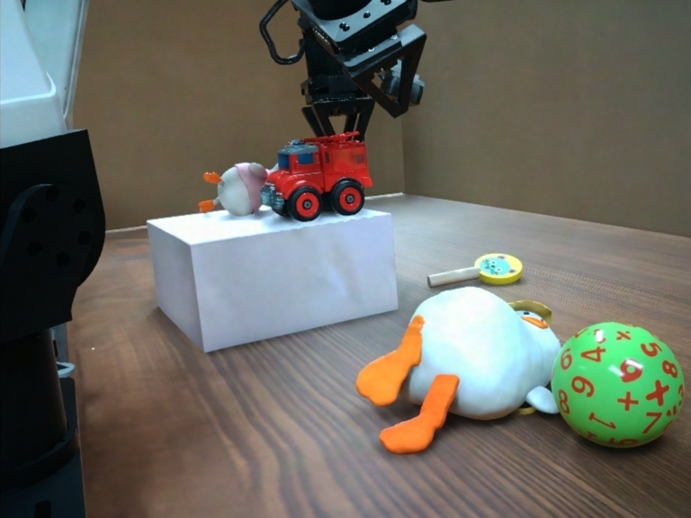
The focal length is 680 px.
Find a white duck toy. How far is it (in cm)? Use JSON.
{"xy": [471, 356], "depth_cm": 37.6}
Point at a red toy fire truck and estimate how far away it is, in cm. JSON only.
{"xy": [285, 191], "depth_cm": 60.6}
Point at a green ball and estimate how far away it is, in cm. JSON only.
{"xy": [641, 373], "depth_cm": 33.2}
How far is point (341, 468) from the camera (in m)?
0.363
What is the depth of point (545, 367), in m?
0.408
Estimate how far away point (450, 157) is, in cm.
135.1
